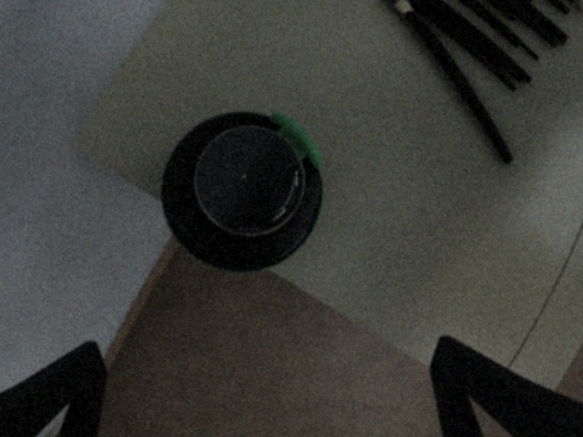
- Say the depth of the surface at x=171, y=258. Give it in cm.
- about 102.3 centimetres
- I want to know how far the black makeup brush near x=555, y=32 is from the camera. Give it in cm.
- about 31.2 centimetres
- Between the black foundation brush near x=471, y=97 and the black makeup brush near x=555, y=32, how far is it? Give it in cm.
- about 14.7 centimetres
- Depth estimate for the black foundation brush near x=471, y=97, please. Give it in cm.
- about 30.0 centimetres
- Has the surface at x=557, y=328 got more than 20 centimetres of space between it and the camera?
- yes
